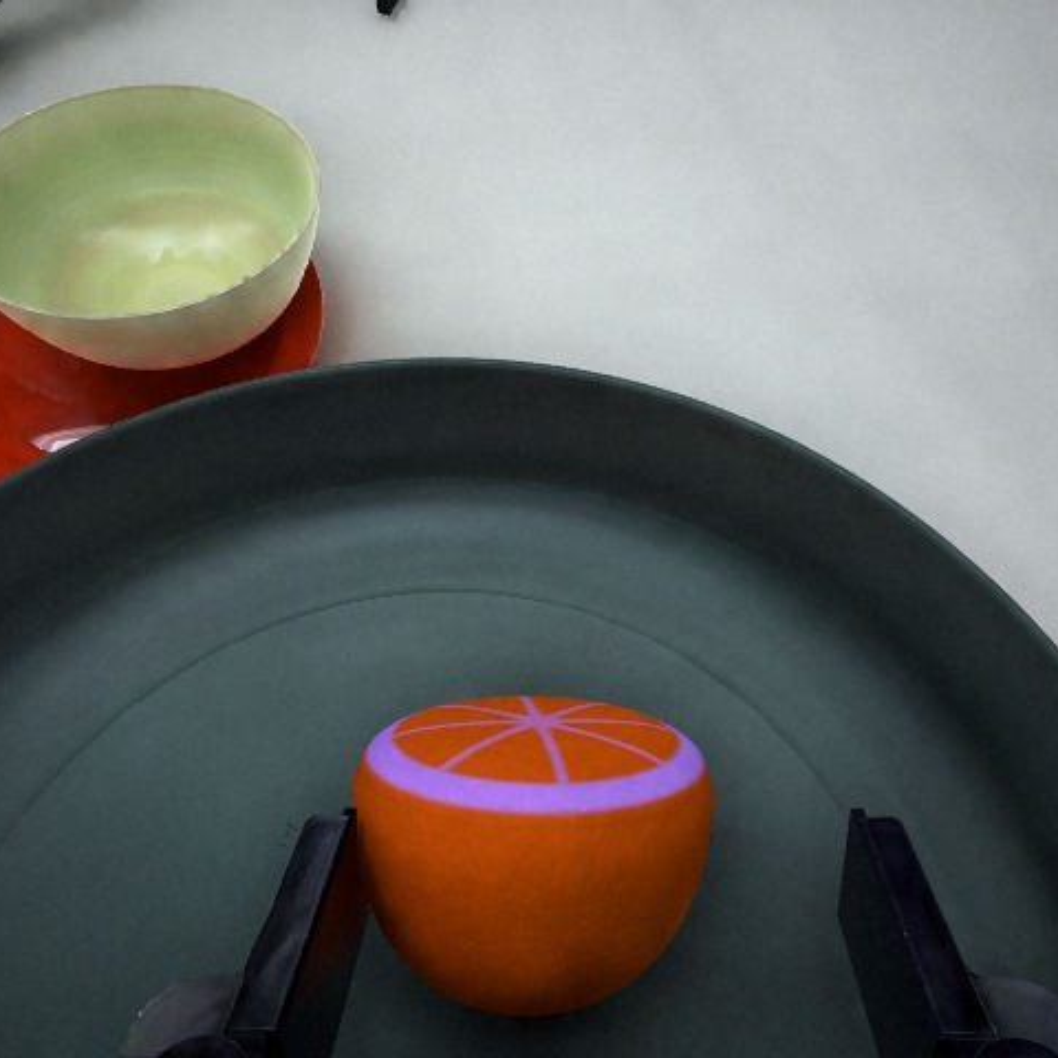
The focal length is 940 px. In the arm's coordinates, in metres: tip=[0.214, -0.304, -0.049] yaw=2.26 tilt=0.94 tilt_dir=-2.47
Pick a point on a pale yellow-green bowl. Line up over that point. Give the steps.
Pale yellow-green bowl: at (126, 203)
Where the gripper would land: (596, 848)
Gap right in the image ≈ -0.122 m
Gap up in the image ≈ 0.159 m
Image right, in the arm's axes = (cos(yaw), sin(yaw)) = (cos(2.26), sin(2.26)) = (-0.636, 0.772)
Image up, in the arm's axes = (-sin(yaw), cos(yaw)) = (-0.772, -0.636)
Move = gap right · image right + gap up · image up = -0.122 · (-0.636, 0.772) + 0.159 · (-0.772, -0.636) = (-0.045, -0.195) m
New position = tip + move = (0.214, -0.304) + (-0.045, -0.195) = (0.169, -0.499) m
Length of the move = √((-0.045)² + (-0.195)²) = 0.200 m
Lined up before moving (within 0.02 m)? 0.200 ≥ 0.02, so no
